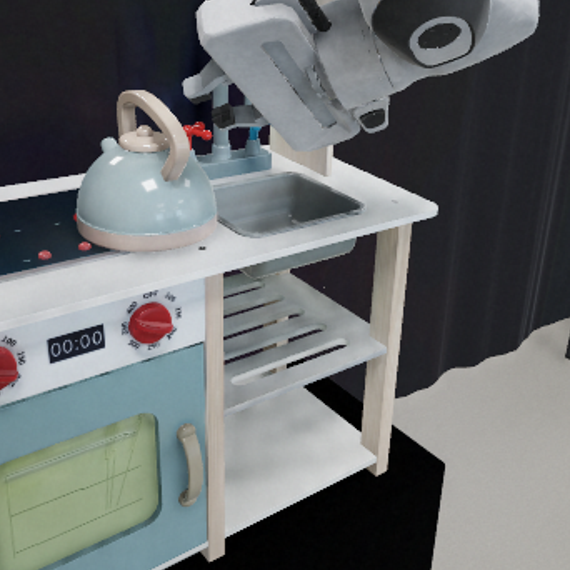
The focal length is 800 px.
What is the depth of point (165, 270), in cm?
70.6
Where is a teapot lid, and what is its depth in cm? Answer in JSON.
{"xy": [137, 139], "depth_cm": 73.4}
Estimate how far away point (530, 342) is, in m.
2.252
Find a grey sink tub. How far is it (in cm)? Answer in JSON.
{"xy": [252, 205], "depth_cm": 94.0}
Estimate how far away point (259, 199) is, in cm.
94.4
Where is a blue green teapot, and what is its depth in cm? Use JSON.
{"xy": [174, 217], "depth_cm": 72.6}
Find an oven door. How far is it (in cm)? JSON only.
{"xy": [5, 477], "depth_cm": 69.0}
